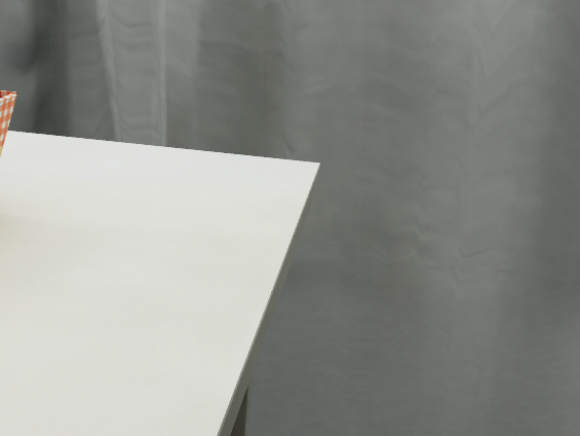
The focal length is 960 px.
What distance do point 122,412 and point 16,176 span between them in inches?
18.25

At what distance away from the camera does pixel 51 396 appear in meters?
0.53

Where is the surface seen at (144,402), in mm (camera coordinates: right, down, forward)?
(-82, 104, 532)

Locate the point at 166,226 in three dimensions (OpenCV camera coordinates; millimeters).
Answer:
(-106, 8, 818)

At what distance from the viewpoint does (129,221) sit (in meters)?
0.82

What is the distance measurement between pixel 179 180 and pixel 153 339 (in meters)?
0.36

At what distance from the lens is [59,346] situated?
23.23 inches

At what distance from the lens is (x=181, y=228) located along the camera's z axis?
816 millimetres

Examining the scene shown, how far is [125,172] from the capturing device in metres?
0.96

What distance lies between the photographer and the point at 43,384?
0.54 meters

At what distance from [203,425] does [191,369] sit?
65 millimetres

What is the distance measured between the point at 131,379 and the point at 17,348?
81 millimetres

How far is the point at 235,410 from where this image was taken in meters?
0.57

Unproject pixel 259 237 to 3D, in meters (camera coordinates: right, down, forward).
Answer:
(-0.026, 0.016, 0.811)

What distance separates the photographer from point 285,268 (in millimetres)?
791

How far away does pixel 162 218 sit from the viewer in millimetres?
838
